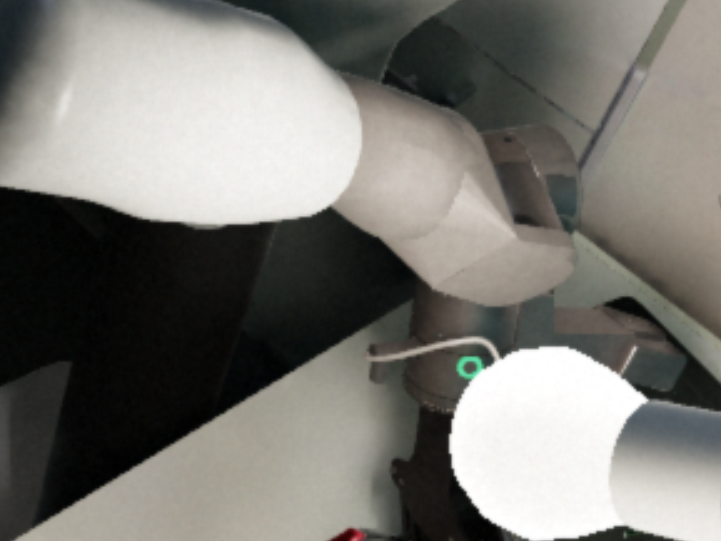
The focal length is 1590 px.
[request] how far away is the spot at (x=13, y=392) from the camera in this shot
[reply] around 1765 mm
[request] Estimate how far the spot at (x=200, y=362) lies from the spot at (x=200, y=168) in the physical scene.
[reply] around 672 mm
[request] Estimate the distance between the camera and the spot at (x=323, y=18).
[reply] around 992 mm
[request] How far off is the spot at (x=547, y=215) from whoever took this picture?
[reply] around 816 mm
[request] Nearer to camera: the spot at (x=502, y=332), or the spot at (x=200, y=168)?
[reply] the spot at (x=200, y=168)
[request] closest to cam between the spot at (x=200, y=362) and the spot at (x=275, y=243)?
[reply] the spot at (x=200, y=362)
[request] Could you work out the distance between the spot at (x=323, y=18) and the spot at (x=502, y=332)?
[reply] around 251 mm
